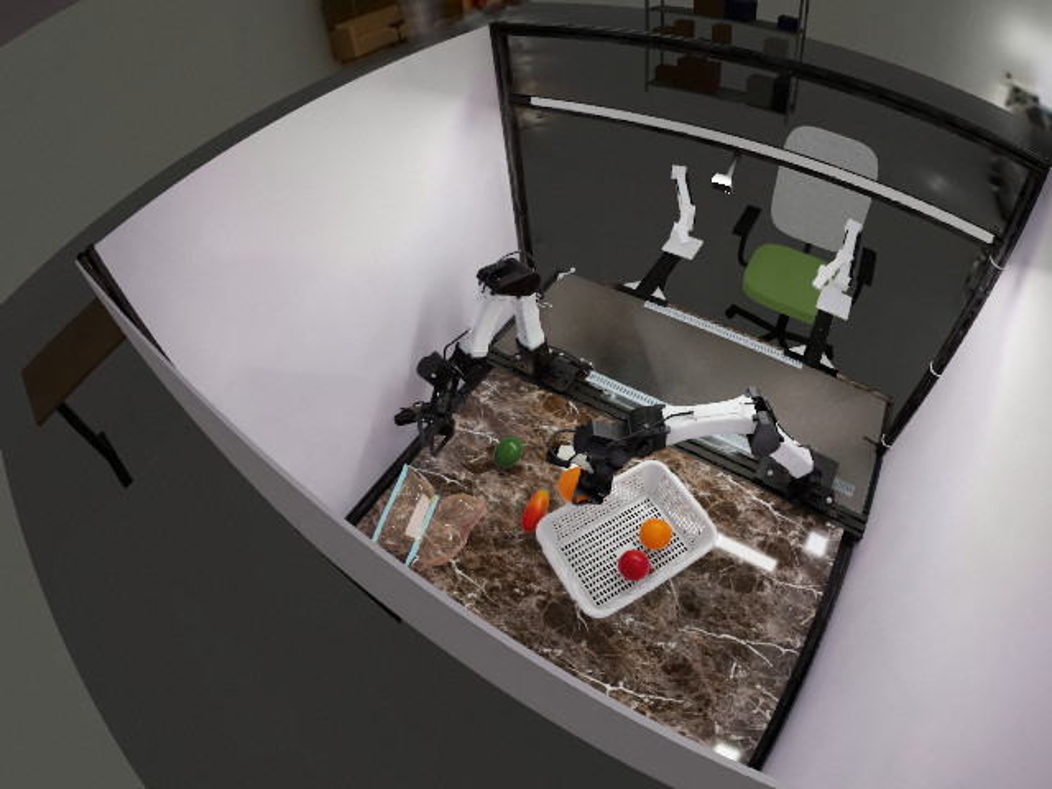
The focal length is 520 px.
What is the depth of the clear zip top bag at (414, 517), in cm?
121.1
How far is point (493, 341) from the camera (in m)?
1.661
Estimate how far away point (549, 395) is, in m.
1.501
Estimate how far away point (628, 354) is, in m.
1.569
